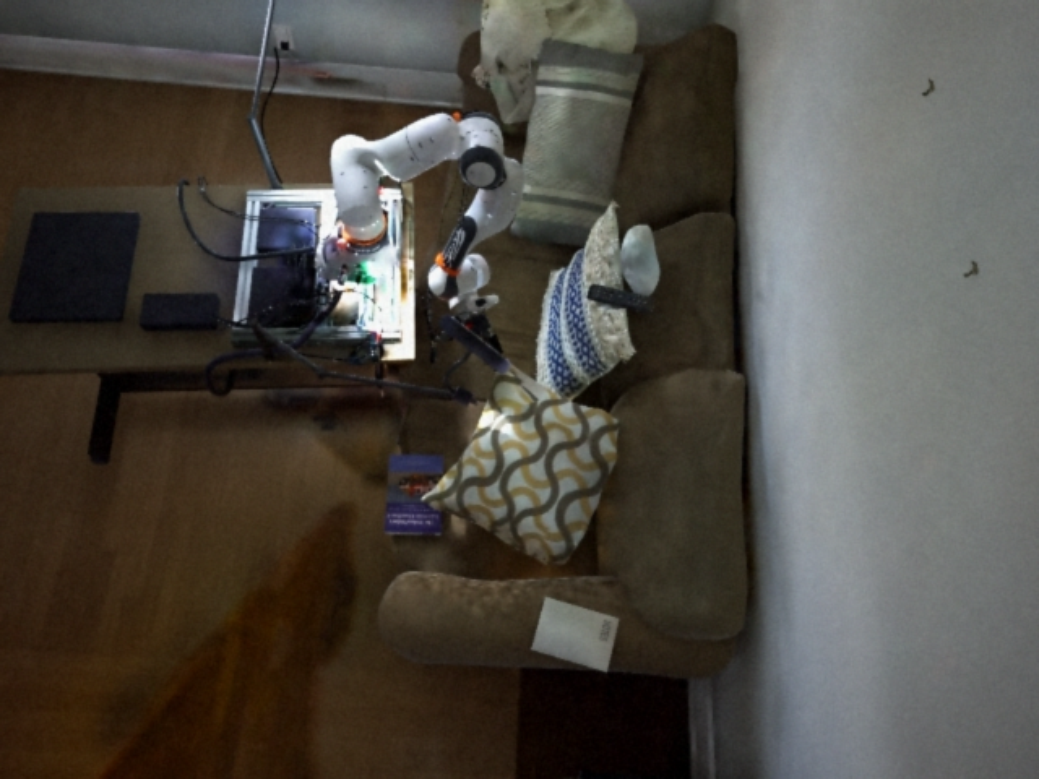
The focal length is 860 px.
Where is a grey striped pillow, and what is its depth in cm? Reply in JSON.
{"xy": [556, 190], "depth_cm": 278.5}
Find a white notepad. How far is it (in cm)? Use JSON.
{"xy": [564, 633], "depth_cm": 207.4}
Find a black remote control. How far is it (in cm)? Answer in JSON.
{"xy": [604, 297], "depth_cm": 233.9}
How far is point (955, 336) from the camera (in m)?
1.283
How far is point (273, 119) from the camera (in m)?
3.633
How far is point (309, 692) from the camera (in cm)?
268.9
